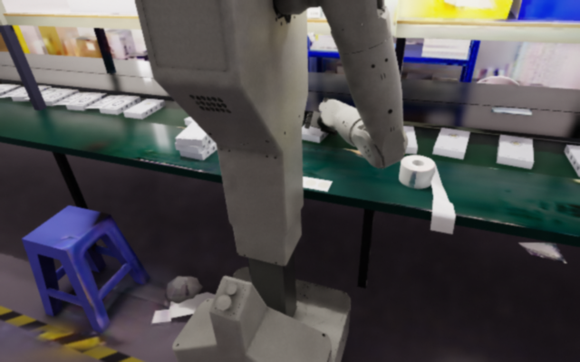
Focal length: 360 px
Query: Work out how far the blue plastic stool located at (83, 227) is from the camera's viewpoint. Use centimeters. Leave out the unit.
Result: 155
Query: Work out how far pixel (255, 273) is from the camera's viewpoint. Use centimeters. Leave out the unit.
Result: 118
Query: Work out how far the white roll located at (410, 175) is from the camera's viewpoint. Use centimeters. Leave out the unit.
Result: 118
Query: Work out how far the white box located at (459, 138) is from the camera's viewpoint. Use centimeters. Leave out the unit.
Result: 142
